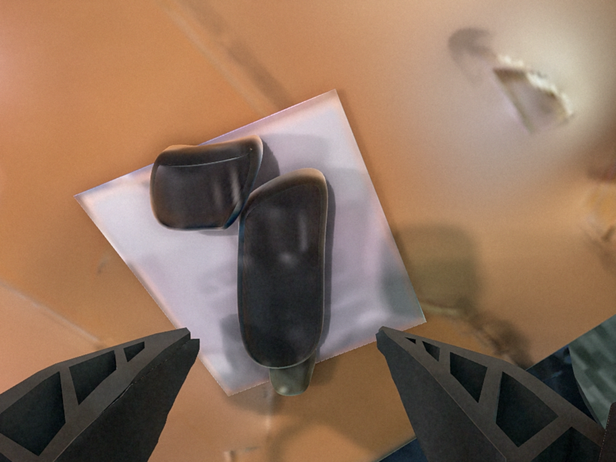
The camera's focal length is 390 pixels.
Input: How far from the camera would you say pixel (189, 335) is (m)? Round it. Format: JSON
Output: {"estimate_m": 0.12}
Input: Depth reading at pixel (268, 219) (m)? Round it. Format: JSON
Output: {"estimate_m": 0.13}
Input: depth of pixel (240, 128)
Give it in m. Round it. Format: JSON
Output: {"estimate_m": 0.13}
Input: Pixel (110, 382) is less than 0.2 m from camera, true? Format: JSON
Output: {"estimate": true}
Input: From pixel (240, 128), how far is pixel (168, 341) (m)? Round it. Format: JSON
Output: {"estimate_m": 0.07}
